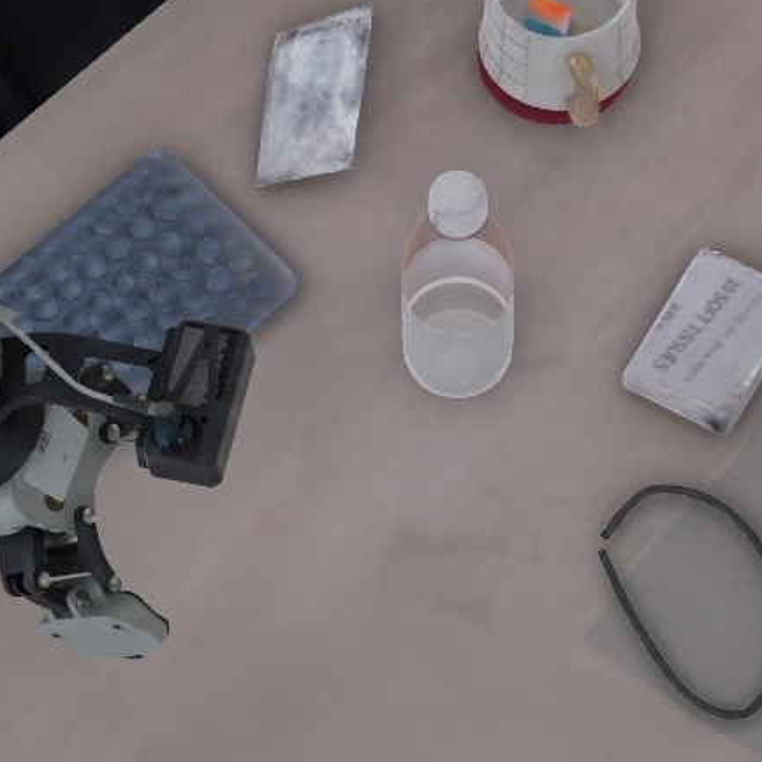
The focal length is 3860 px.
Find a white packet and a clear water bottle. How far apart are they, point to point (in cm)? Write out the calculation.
White packet: at (717, 301), depth ≈ 206.5 cm
Clear water bottle: at (449, 273), depth ≈ 194.8 cm
Difference in the image plane ≈ 14.5 cm
Depth difference = 206.5 - 194.8 = 11.7 cm
Total distance = √(difference in the image plane² + depth difference²) = √(14.5² + 11.7²) = 18.6 cm
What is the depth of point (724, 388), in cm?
203.7
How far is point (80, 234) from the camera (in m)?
2.094
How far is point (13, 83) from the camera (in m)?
2.637
